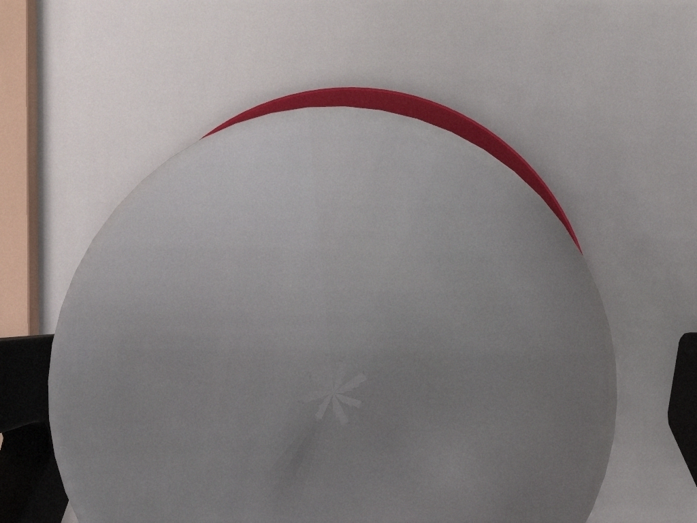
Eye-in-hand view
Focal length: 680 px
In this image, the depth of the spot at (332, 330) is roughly 71 millimeters.
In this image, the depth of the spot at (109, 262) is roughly 71 millimeters.
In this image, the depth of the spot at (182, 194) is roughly 71 millimeters.
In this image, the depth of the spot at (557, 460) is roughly 71 millimeters.
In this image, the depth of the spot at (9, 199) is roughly 123 millimeters.
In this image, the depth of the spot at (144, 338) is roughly 71 millimeters.
